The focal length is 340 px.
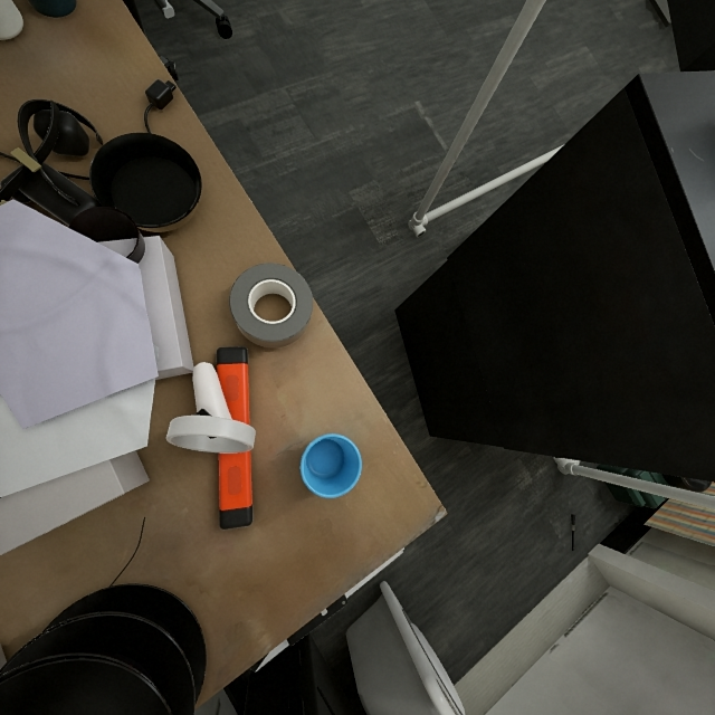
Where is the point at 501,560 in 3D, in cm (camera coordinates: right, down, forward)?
(52.4, 74.0, 125.6)

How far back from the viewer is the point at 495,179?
1.49 metres

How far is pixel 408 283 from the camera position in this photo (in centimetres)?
135.7

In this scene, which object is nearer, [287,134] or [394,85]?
[287,134]

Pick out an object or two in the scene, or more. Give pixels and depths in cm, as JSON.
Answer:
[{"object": "small blue cup", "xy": [326, 459], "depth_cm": 49.8}, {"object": "papers", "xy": [130, 427], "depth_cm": 38.6}, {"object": "black bowl", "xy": [167, 178], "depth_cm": 51.1}, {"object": "filament spool", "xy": [146, 659], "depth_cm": 36.3}, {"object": "grey tape roll", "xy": [248, 289], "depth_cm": 46.7}]

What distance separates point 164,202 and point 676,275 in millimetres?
685

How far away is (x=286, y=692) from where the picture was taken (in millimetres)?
872

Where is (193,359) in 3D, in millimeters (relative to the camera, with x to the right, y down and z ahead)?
(-231, 2, 486)

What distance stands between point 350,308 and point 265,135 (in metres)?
0.75

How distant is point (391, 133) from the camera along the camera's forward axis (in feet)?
4.77

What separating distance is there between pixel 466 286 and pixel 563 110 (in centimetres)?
153.7

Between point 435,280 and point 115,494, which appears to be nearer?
point 115,494

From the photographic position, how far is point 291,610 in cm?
46.1

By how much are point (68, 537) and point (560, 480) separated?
1.51 metres

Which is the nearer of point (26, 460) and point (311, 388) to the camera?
point (26, 460)

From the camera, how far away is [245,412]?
0.47 meters

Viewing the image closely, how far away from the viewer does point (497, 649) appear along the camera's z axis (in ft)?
3.93

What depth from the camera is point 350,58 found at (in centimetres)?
147.0
